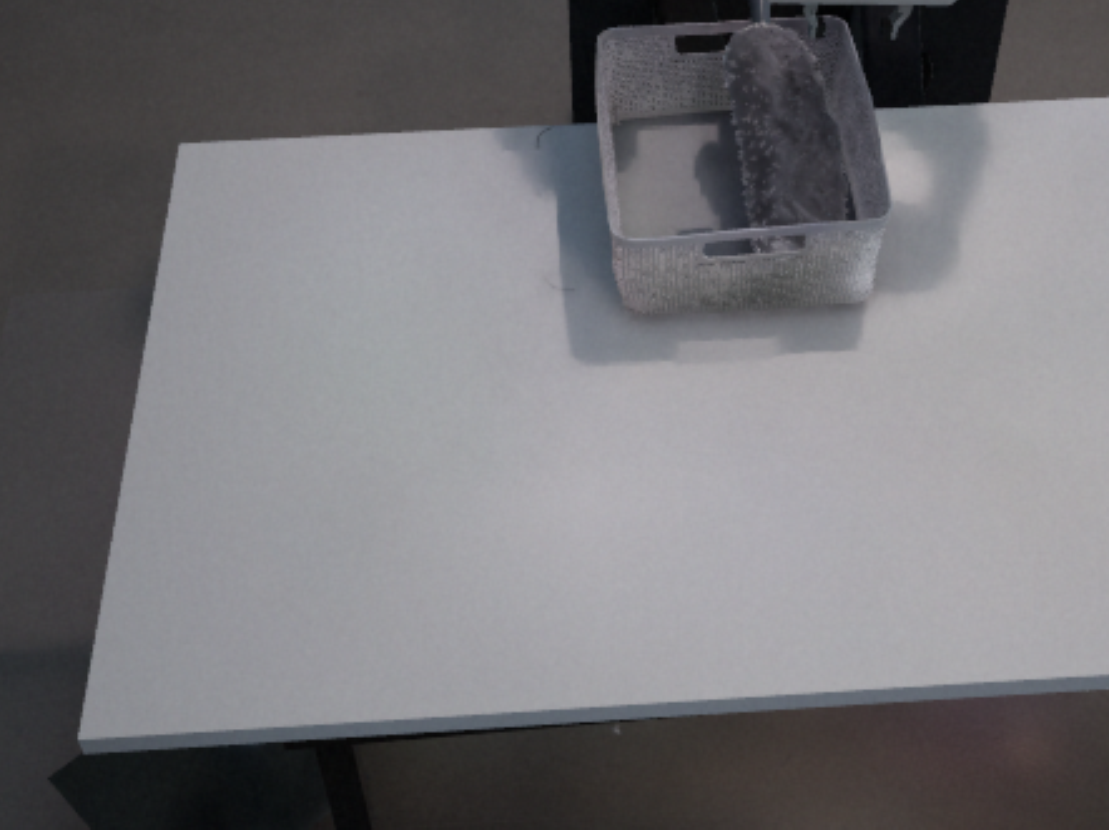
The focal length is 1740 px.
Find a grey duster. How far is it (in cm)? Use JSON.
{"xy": [781, 116], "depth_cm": 182.1}
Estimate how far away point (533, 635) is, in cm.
153.3
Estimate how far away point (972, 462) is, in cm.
166.3
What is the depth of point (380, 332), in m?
1.79
